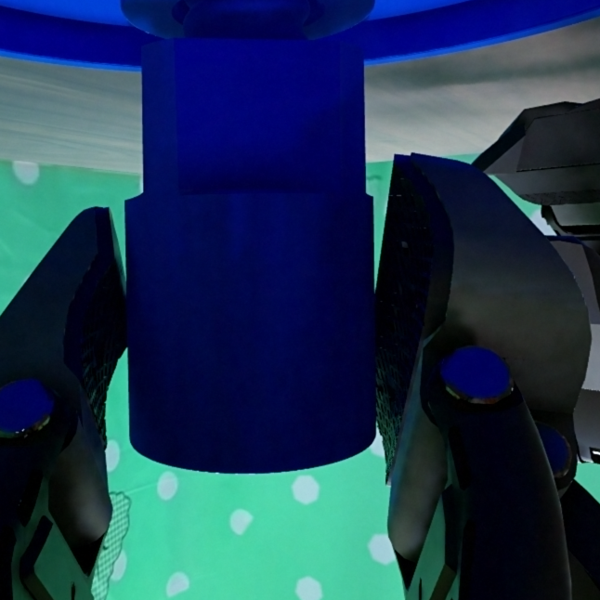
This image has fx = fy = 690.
Camera distance of the point at <597, 313> (inches)?
=> Somewhere near 6.9 inches.
Camera distance of the blue column at <246, 175> (inches)?
=> Somewhere near 4.0 inches.
Camera distance of the point at <404, 148> (inches)?
=> Somewhere near 21.9 inches.
Camera distance of the point at <319, 274> (inches)?
=> Somewhere near 4.1 inches.
Camera distance of the point at <495, 541> (inches)?
=> Somewhere near 2.6 inches.
